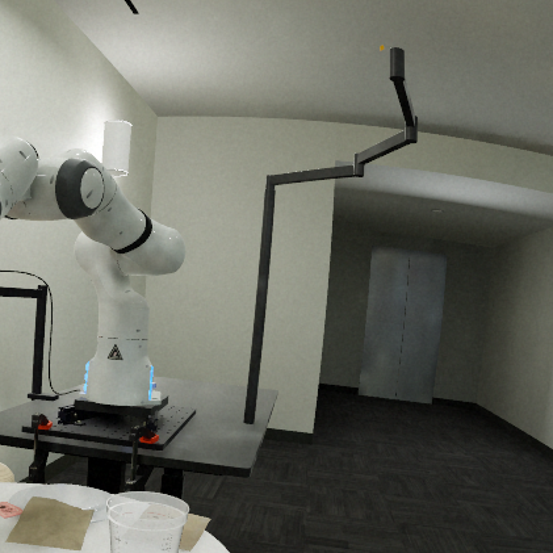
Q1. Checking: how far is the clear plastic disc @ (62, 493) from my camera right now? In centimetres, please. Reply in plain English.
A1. In this image, the depth of the clear plastic disc @ (62, 493) is roughly 84.2 centimeters.

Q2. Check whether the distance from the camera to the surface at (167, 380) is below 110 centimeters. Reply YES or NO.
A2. NO

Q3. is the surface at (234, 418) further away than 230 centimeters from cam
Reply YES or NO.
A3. NO

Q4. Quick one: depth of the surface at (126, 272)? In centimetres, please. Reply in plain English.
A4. The distance between the lens and the surface at (126, 272) is 120.5 centimeters.

